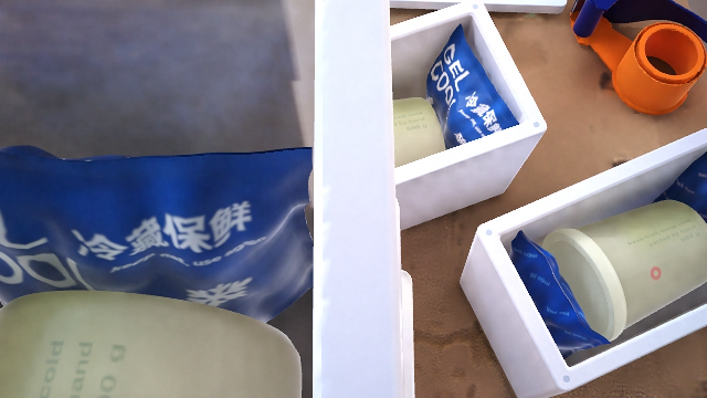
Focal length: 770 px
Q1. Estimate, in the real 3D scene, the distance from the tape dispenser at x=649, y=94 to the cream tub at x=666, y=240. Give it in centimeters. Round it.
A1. Around 22 centimeters, point to point.

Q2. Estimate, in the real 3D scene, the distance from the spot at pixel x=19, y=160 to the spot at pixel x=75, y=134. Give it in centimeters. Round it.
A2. Around 7 centimeters, point to point.

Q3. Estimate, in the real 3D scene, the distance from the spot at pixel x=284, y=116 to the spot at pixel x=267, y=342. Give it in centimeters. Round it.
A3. Around 6 centimeters, point to point.

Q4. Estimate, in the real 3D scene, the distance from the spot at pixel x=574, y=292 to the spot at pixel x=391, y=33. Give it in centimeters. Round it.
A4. Around 28 centimeters, point to point.

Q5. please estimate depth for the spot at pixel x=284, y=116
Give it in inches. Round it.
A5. 9 inches or so.

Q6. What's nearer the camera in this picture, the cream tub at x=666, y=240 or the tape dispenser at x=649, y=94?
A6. The cream tub is nearer.

